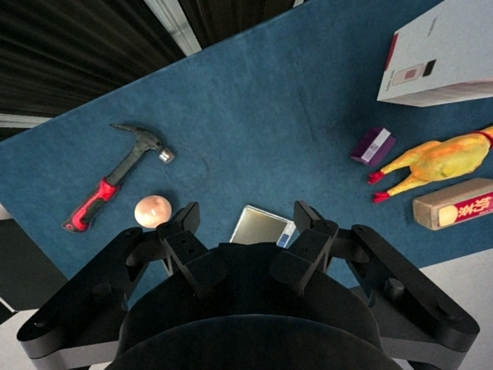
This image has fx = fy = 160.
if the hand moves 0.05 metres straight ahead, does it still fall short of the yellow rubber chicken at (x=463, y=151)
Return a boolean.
True
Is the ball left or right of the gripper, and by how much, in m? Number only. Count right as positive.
-0.171
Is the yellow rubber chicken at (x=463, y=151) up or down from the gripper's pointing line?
up
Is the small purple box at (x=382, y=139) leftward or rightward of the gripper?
right
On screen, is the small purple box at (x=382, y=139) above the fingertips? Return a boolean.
True
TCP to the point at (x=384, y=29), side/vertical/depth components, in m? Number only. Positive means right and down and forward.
(0.223, -0.229, 0.183)
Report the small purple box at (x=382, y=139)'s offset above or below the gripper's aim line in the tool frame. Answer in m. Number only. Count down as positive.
-0.059
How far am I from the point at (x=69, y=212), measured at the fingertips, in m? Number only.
0.427
